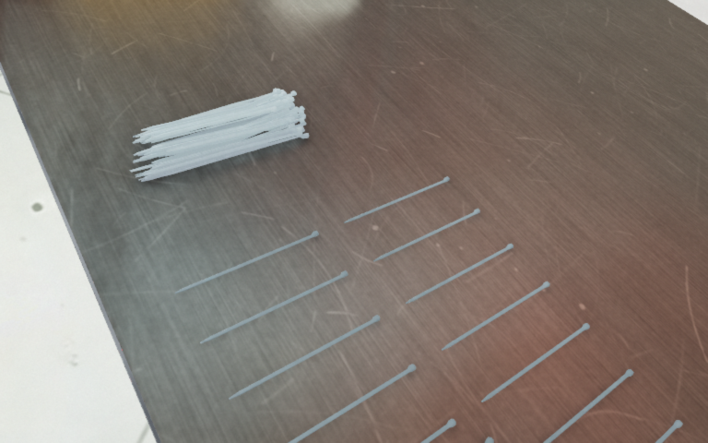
Estimate depth: the spot at (373, 394).
About 330 mm
Length of the straight line joining the spot at (190, 138) and the spot at (373, 394)?
About 248 mm
Taking 200 mm as the threshold, is the spot at (451, 425) beyond it from the camera?
Yes
Which of the spot at (235, 149) and the spot at (252, 262) is at the front, depth-wise?
The spot at (252, 262)
Would you say the spot at (190, 138) lies more than 1000 mm from where the camera is?
No
dist the spot at (193, 124) to the spot at (253, 150)?
About 56 mm
camera to the spot at (253, 150) distance pls
About 449 mm
